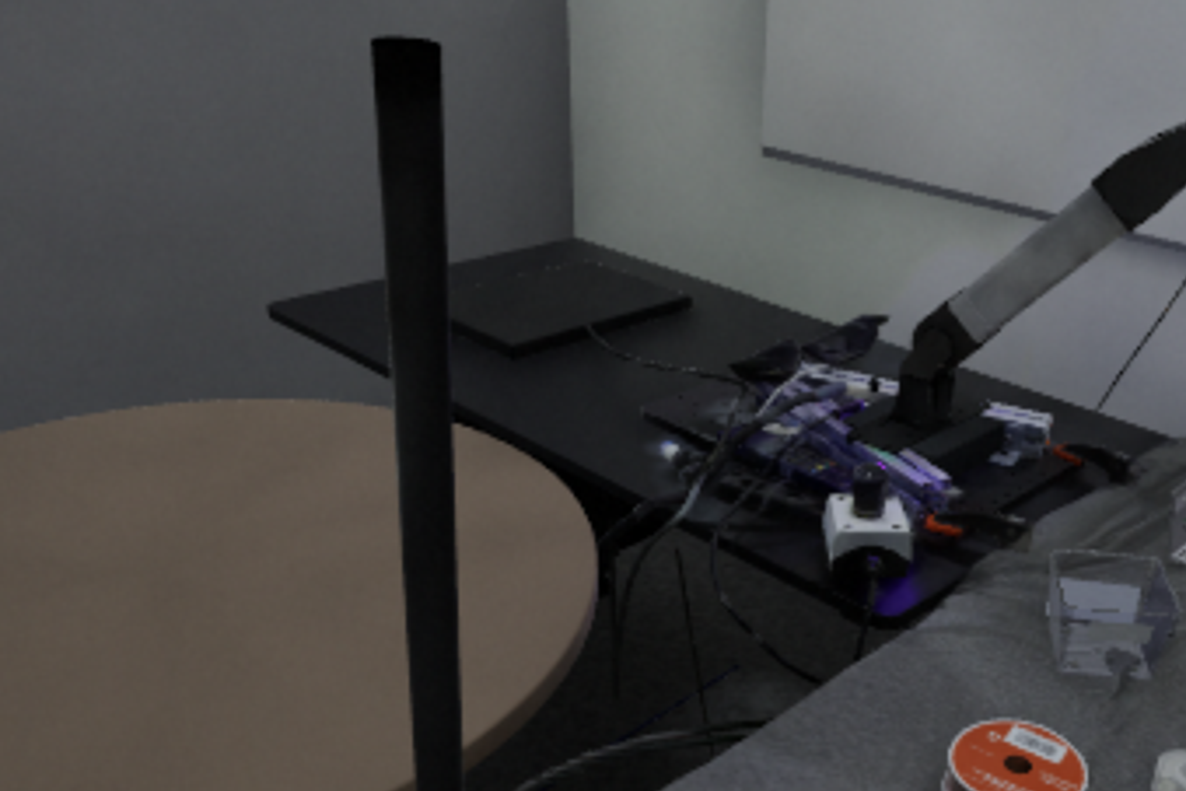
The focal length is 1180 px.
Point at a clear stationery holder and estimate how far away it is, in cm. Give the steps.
Location: (1093, 621)
Opposite edges: (1046, 611), (1178, 619)
Apparent span = √((1178 − 1046)² + (619 − 611)²) = 132 px
True span ≈ 11.3 cm
Depth = focal length × true span ÷ apparent span = 1180 × 11.3 ÷ 132 = 101.0 cm
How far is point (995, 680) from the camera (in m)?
1.02
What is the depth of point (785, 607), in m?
2.44
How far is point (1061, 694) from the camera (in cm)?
100.6
